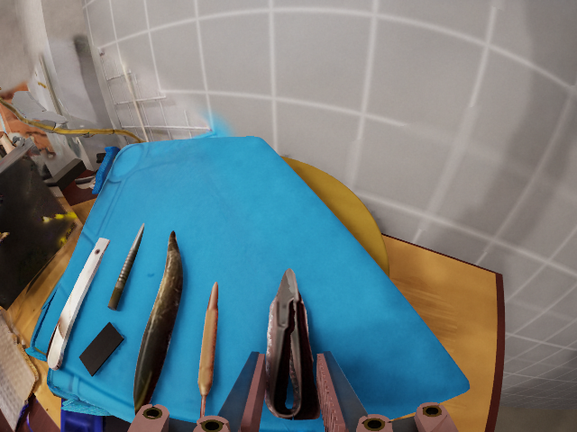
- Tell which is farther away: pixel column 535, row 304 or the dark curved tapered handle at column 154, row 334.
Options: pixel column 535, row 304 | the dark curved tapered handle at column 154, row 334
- pixel column 535, row 304
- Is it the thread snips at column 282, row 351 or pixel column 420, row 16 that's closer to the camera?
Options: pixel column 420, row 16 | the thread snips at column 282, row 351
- the thread snips at column 282, row 351
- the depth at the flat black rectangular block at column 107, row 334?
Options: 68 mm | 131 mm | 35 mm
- 131 mm
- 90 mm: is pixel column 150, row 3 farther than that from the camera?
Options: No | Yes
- Yes
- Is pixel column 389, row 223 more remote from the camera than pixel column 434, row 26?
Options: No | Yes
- Yes
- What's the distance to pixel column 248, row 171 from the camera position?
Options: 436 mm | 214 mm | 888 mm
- 214 mm
